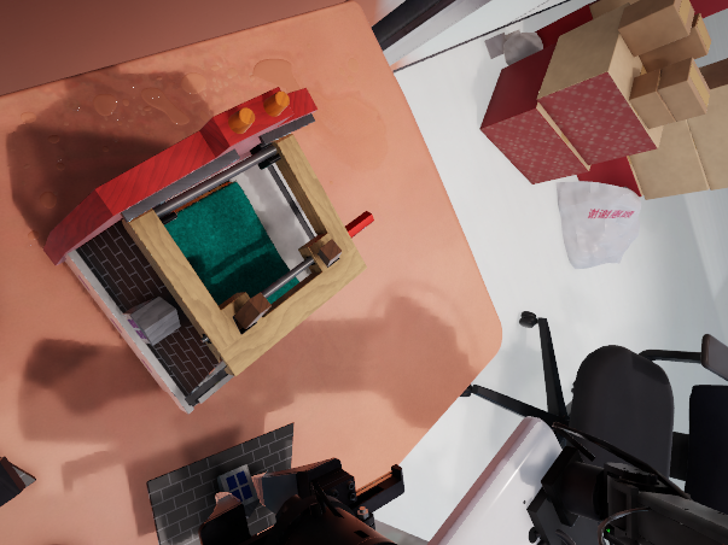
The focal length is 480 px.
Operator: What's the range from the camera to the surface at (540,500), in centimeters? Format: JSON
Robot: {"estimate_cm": 58.8}
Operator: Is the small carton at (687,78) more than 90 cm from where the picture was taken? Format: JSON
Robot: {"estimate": true}
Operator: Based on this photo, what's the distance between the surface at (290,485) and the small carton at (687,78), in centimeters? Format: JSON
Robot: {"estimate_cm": 152.3}
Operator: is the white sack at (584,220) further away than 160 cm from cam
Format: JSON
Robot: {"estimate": true}
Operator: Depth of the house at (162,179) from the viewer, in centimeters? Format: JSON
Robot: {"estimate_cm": 21.7}
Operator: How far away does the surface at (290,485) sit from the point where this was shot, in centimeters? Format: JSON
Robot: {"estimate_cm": 32.6}
